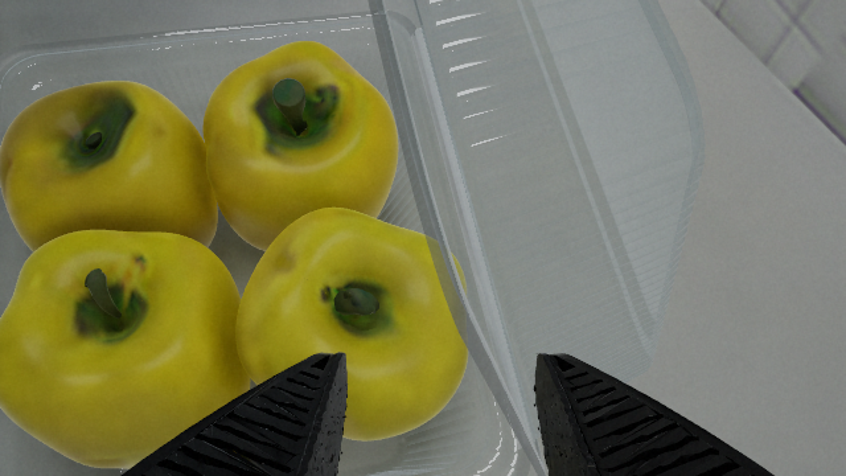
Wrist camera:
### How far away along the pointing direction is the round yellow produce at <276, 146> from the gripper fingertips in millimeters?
142

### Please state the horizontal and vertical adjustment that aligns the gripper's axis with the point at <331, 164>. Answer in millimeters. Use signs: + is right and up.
(-37, -19)

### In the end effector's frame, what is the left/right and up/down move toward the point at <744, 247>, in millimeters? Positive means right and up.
(+151, -87)

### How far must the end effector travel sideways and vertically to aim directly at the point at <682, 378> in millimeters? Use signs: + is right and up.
(+109, -119)

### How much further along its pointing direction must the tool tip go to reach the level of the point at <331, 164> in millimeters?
137

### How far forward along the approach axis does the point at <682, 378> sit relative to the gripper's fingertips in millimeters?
136

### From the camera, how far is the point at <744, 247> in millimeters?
346

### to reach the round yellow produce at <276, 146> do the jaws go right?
No.

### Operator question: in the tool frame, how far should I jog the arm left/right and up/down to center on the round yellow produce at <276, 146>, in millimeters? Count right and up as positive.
(-57, -14)

